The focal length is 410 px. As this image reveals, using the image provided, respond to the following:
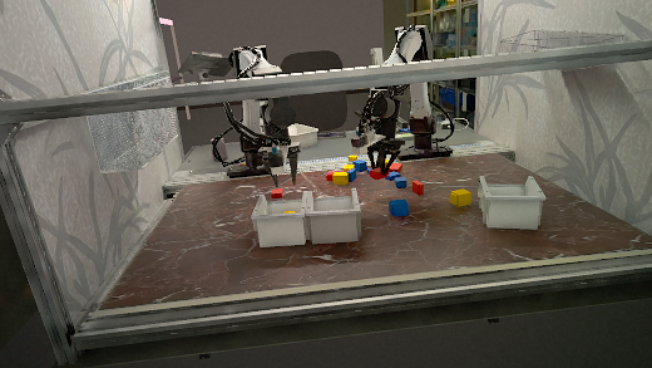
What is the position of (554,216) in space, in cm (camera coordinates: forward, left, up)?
(97.8, -53.6, -7.6)

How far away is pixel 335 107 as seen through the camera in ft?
9.704

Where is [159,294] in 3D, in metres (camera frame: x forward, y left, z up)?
(0.788, 0.320, -0.212)

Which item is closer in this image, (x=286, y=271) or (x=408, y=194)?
(x=286, y=271)

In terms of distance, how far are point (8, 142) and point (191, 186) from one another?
0.784 m

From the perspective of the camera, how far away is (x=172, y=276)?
0.847m

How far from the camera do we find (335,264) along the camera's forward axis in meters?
0.845

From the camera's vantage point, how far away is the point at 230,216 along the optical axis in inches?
44.14

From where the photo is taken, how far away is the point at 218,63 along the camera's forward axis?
69.41 inches

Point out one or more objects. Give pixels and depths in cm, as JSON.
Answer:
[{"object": "white storage bin", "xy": [329, 225], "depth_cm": 91.9}, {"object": "mesh basket", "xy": [146, 162], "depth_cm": 96.3}]

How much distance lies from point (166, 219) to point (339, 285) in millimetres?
599

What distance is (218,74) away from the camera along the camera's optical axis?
6.025ft

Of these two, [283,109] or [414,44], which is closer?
[283,109]

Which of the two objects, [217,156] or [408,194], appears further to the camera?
[217,156]

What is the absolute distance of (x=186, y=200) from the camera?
1271 mm

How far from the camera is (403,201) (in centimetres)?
104.6

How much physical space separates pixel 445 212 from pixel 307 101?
202.9cm

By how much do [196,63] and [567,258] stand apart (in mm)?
1504
